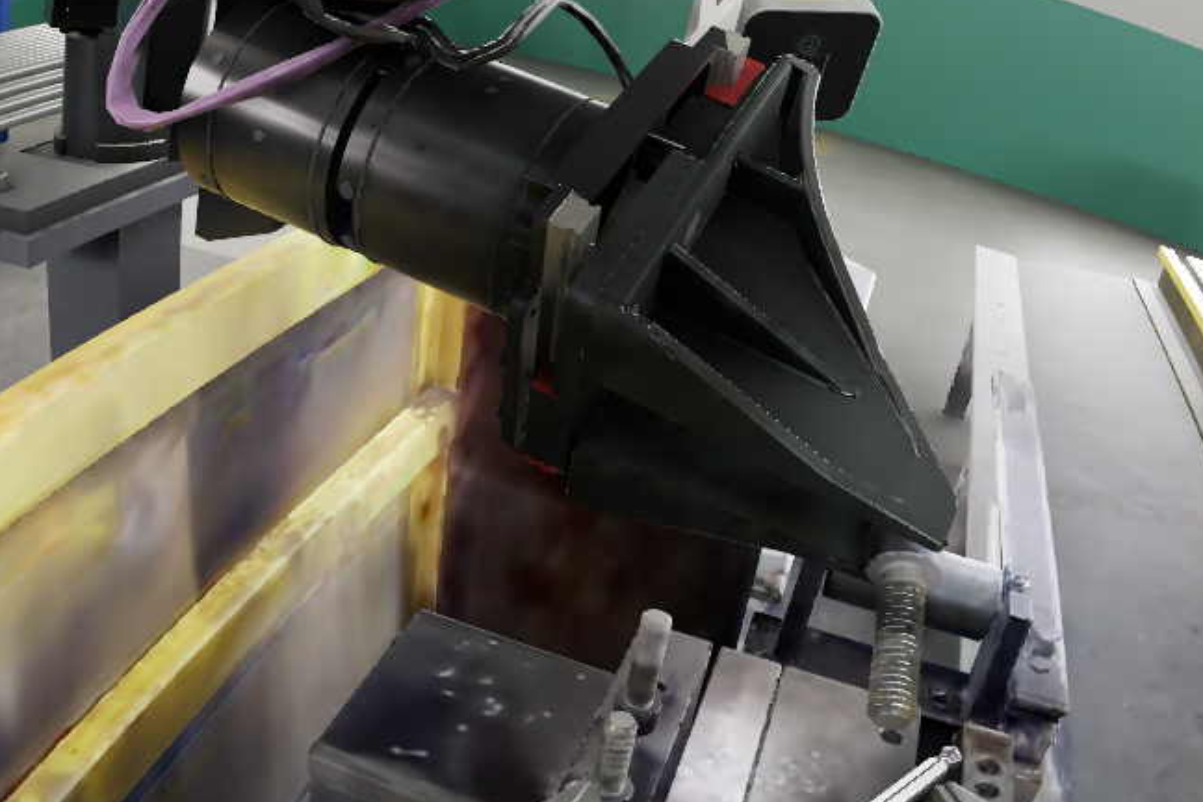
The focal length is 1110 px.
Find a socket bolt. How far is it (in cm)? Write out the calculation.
Pixel: (897, 643)
Endpoints: (904, 538), (904, 727)
Size in pixels = 727 - 538 = 189 px
Physical size: about 3.8 cm
Depth = focal length * physical size / size in pixels = 1110 * 3.8 / 189 = 22.3 cm
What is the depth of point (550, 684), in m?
0.40
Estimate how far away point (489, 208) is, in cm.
22.6
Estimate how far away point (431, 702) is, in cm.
37.8
